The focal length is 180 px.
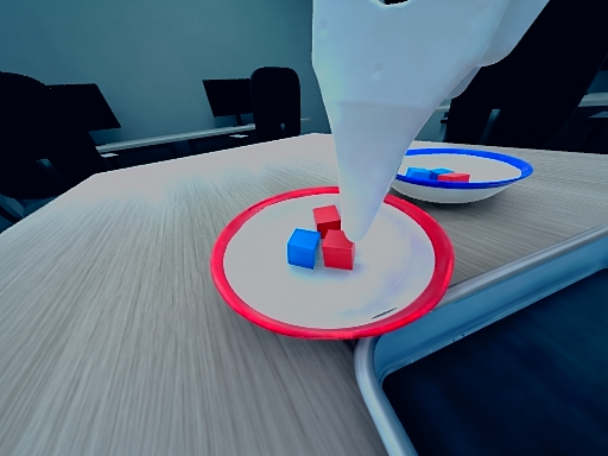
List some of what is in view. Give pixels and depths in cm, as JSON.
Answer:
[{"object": "red block", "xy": [339, 245], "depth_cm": 11.5}, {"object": "blue block", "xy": [306, 252], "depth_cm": 11.9}]

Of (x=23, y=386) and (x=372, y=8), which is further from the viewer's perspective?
(x=23, y=386)

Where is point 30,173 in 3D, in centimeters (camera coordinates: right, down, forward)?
(-148.1, -29.2, 96.7)

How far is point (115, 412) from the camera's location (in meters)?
0.079

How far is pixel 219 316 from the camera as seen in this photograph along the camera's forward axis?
112 mm

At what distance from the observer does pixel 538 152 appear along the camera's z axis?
311 millimetres

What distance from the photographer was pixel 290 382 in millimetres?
81

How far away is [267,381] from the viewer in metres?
0.083

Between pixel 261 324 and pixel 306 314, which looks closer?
pixel 261 324

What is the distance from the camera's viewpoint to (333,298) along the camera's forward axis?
10.3 centimetres

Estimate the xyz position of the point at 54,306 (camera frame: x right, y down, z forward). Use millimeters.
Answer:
(-183, 58, 131)

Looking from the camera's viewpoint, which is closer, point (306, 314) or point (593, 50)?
point (306, 314)

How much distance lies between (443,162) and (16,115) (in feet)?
5.834

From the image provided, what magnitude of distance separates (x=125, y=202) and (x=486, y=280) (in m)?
0.450

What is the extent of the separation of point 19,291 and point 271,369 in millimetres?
229

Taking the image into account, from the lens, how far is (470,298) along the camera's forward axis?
0.079 metres

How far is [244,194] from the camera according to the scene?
0.925 ft

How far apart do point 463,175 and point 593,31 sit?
1116 mm
